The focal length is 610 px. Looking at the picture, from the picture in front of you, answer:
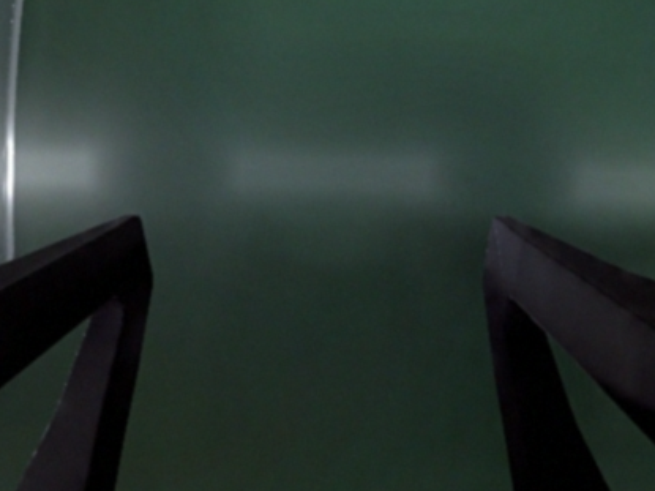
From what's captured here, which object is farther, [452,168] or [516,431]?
[452,168]

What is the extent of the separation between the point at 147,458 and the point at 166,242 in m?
0.071

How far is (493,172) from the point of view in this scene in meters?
0.169

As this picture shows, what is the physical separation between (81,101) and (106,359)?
0.366 feet

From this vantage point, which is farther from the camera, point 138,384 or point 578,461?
point 138,384

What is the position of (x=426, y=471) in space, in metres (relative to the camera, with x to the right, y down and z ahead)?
(0.030, 0.071, 0.180)

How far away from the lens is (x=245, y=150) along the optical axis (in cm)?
17.1

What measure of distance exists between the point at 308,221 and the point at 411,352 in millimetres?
49

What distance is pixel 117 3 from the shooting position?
16.7cm

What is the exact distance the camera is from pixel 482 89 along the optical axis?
0.167 m

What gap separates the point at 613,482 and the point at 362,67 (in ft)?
0.515

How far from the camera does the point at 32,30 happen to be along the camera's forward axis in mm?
168

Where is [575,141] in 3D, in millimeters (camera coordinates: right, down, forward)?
(73, -30, 168)

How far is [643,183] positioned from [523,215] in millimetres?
41

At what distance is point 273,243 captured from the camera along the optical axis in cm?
17.3

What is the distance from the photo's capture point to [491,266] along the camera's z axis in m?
0.096

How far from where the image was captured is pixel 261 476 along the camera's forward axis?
181mm

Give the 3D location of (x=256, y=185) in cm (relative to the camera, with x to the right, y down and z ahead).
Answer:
(-2.0, -1.7, 17.2)

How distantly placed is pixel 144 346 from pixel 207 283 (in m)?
0.029

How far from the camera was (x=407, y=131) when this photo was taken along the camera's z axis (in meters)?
0.169
